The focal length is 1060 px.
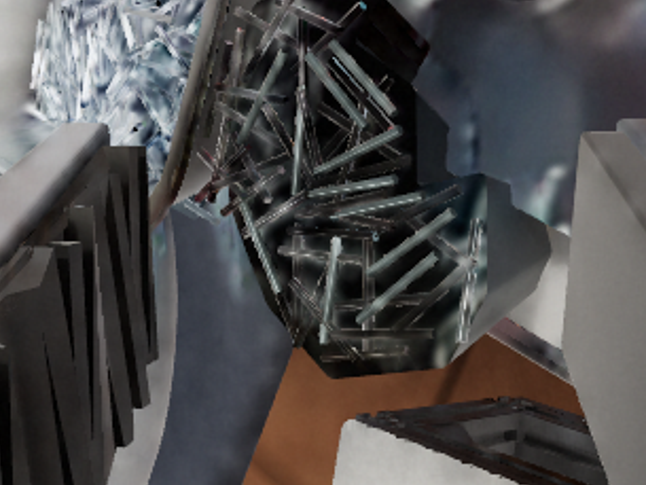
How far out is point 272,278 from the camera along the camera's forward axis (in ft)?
0.720

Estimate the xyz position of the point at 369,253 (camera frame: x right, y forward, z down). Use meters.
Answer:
(0.009, 0.204, 0.002)

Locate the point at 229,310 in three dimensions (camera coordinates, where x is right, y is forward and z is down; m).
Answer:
(-0.059, 0.668, 0.043)

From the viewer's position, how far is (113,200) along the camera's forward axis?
0.074 meters

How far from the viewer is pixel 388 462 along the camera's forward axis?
1.837ft

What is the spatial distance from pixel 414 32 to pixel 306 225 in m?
0.045

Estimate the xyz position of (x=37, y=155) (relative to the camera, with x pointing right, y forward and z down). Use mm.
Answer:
(-21, 77, -6)

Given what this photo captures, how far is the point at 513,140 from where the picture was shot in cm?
20.9

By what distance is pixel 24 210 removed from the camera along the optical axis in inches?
2.58

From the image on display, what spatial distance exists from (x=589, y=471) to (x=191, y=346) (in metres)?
0.259

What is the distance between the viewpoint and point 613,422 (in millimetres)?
71

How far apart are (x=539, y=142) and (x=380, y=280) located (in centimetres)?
4.0

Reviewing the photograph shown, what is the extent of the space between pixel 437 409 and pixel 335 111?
443 mm

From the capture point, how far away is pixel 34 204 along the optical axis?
0.067m

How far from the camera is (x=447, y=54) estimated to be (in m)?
0.221

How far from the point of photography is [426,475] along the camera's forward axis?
1.782 feet
